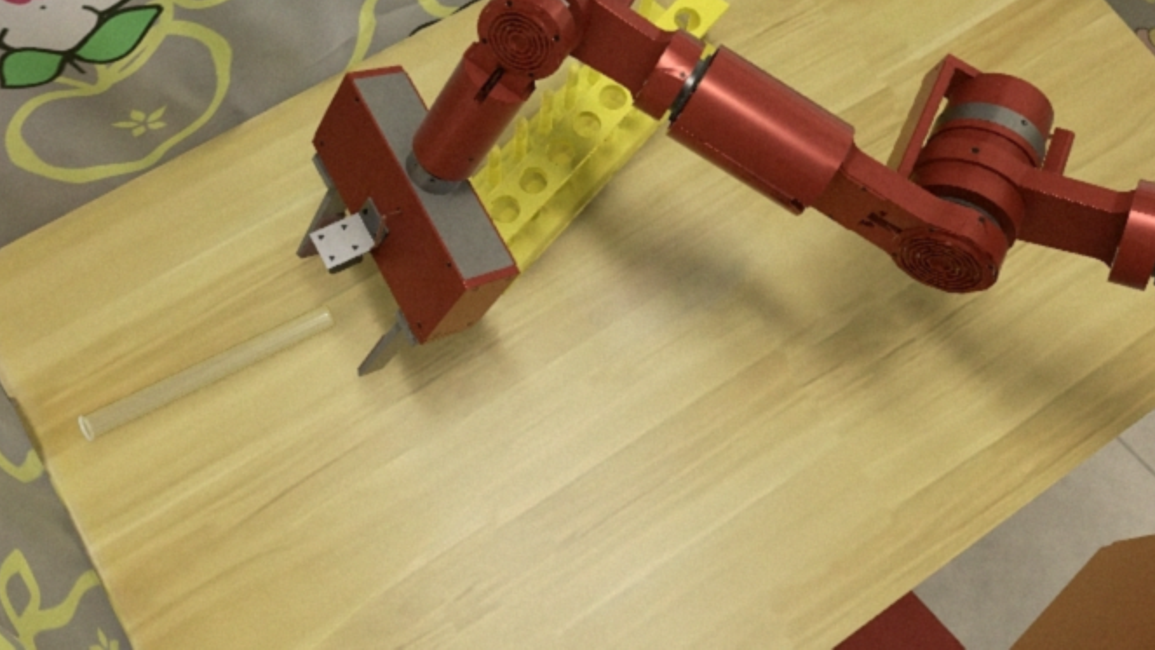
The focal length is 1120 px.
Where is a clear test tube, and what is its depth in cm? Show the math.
Pixel: (103, 417)
Edges: (82, 430), (331, 313)
Apparent size = √((331 − 82)² + (430 − 313)²) = 275 px
Real size ≈ 19.7 cm
Depth = focal length × real size ÷ apparent size = 1120 × 19.7 ÷ 275 = 80.2 cm
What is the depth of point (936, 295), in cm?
91.8
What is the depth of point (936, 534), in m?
0.850
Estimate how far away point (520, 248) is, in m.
0.896
